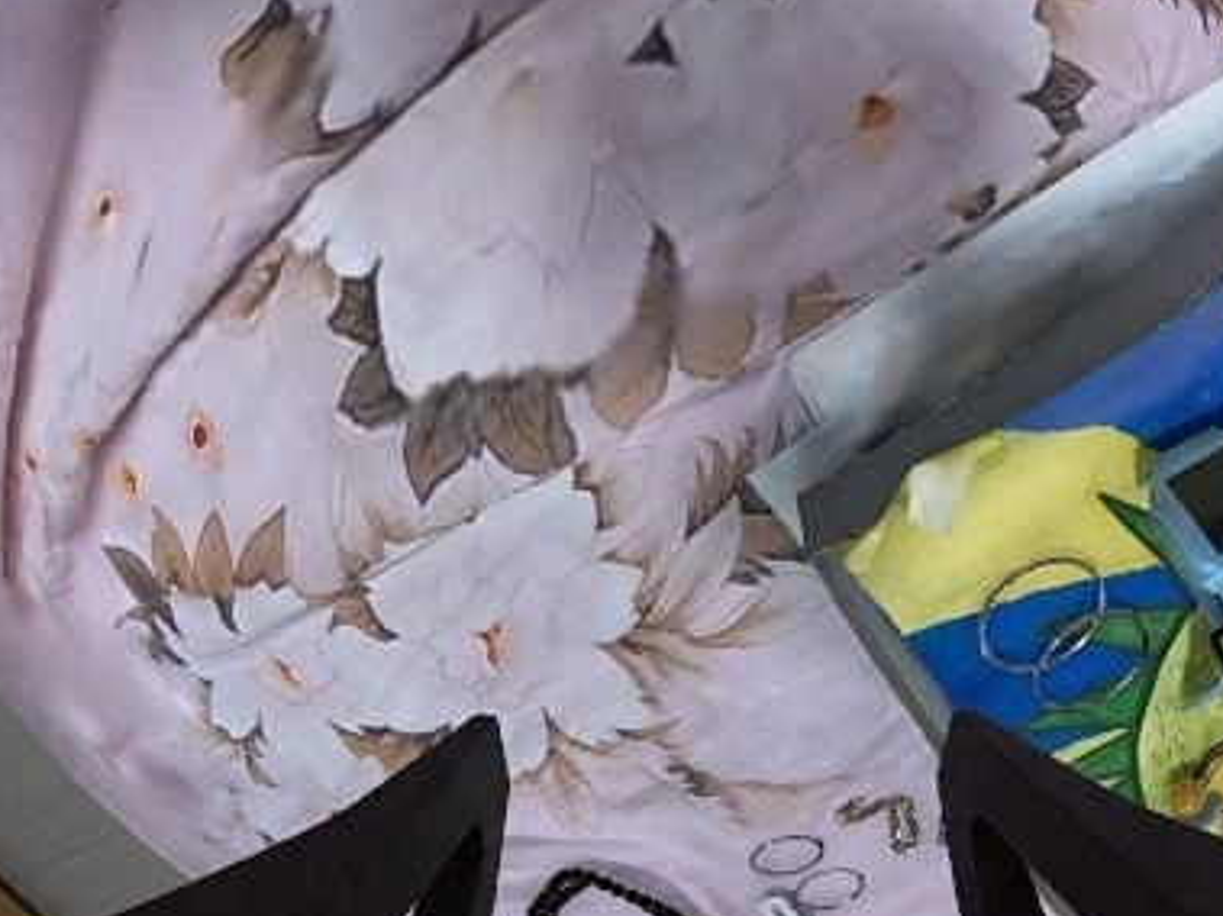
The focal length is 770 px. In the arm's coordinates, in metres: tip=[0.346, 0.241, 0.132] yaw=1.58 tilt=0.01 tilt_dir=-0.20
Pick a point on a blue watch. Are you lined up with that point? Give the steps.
Blue watch: pixel (1214, 527)
Going straight down, the gripper lands at: (710, 425)
Offset right in the image: about 0.138 m
Offset up in the image: about -0.016 m
Image right, in the arm's axes = (cos(yaw), sin(yaw)) = (cos(1.58), sin(1.58)) = (-0.009, 1.000)
Image up, in the arm's axes = (-sin(yaw), cos(yaw)) = (-1.000, -0.009)
Move = offset right * image right + offset up * image up = 0.138 * (-0.009, 1.000) + (-0.016) * (-1.000, -0.009) = (0.015, 0.138) m
Target = tip + move = (0.346, 0.241) + (0.015, 0.138) = (0.361, 0.379) m
Length of the move = sqrt(0.015^2 + 0.138^2) = 0.139 m
Lined up (within 0.02 m)? 0.139 >= 0.02, so no
